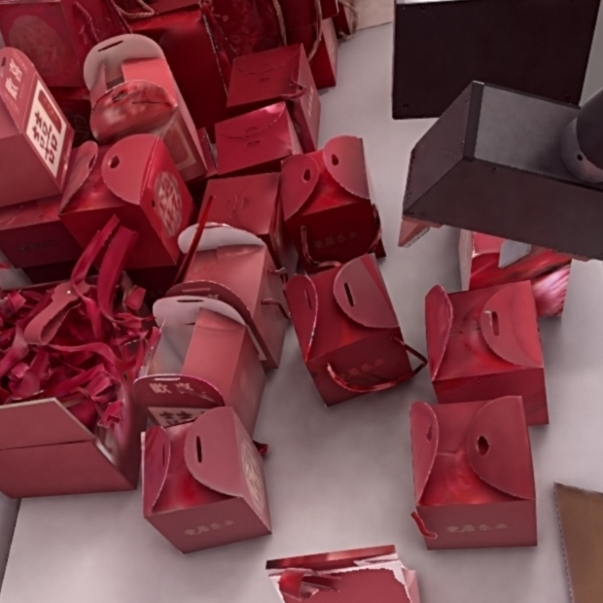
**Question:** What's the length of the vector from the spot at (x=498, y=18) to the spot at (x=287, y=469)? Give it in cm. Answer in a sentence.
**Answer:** distance from the spot at (x=498, y=18) to the spot at (x=287, y=469) is roughly 41 centimeters

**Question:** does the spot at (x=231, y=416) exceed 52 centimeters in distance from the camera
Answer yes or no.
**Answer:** yes

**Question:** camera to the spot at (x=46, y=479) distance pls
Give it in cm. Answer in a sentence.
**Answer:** As far as I can tell, the spot at (x=46, y=479) is 80 centimeters from the camera.

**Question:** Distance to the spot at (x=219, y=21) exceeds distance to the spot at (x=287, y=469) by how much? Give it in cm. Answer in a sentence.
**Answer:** Along the viewing axis, the spot at (x=219, y=21) lies beyond the spot at (x=287, y=469) by 38 centimeters.

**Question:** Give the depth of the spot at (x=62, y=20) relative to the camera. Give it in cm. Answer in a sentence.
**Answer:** In camera coordinates, the spot at (x=62, y=20) has a depth of 89 centimeters.

